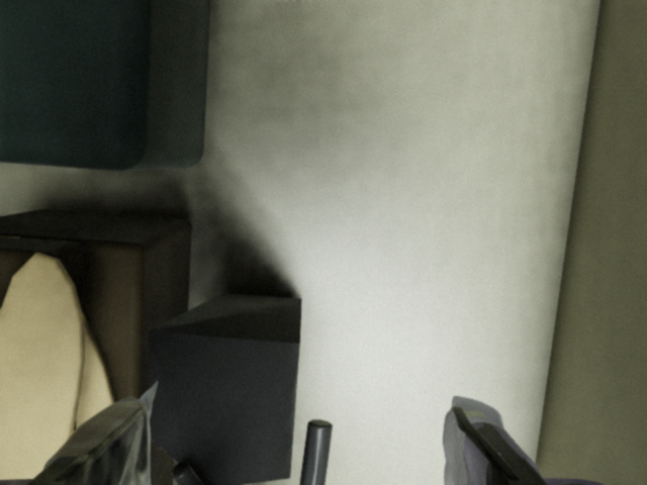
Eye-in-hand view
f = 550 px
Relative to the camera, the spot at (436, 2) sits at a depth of 29 cm.
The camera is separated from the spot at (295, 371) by 23 cm.
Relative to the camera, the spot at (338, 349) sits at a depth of 31 cm.
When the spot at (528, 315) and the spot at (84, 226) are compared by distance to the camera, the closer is the spot at (84, 226).
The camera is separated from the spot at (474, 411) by 11 cm.
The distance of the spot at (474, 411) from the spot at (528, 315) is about 22 cm.
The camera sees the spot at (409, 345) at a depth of 31 cm.
